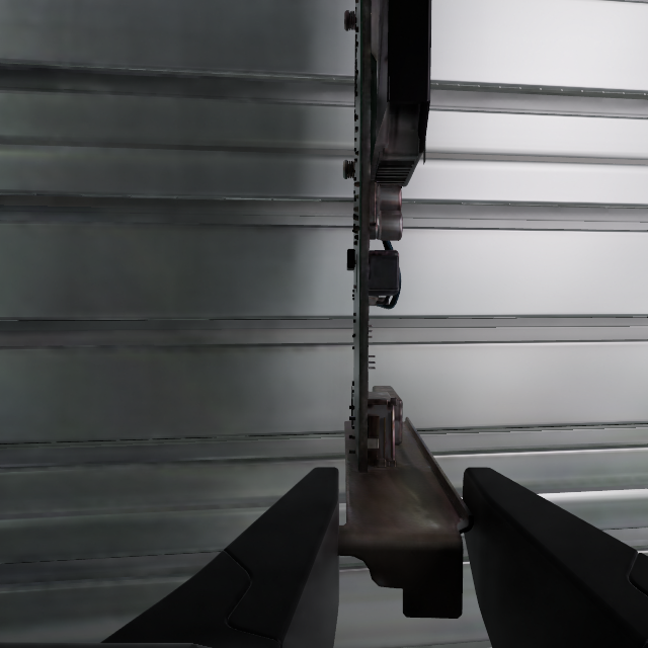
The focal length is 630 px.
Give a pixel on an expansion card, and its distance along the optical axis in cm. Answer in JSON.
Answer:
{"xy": [391, 469], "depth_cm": 13.1}

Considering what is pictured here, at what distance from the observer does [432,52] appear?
212 millimetres

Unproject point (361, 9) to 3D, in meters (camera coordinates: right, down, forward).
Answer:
(0.008, -0.063, 0.126)

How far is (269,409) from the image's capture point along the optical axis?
21.4 centimetres

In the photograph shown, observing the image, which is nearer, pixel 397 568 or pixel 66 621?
pixel 397 568

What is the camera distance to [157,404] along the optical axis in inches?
8.20

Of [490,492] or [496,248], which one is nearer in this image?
[490,492]

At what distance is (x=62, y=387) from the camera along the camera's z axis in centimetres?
20.4

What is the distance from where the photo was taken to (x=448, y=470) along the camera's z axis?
0.737 ft

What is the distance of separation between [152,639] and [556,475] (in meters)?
0.205

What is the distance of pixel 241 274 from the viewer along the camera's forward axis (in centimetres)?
20.9

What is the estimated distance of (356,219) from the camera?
135 millimetres

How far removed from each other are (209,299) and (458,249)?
3.43 inches

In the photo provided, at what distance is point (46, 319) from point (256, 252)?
7.1 cm

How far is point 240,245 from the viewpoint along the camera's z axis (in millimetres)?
208

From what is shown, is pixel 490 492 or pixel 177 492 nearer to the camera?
pixel 490 492

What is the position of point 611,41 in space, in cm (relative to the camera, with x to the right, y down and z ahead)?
(10.0, -9.9, 22.0)

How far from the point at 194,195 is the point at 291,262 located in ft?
0.125
